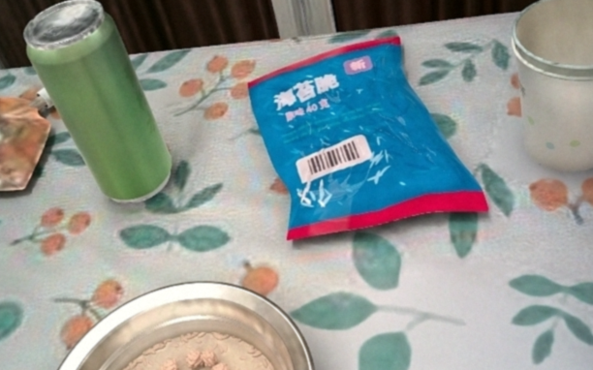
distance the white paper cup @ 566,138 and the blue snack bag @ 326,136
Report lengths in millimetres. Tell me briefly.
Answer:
Roughly 144 mm.
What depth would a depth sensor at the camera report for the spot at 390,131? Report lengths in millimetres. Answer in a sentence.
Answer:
It's roughly 449 mm from the lens.
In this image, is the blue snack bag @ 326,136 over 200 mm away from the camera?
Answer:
Yes
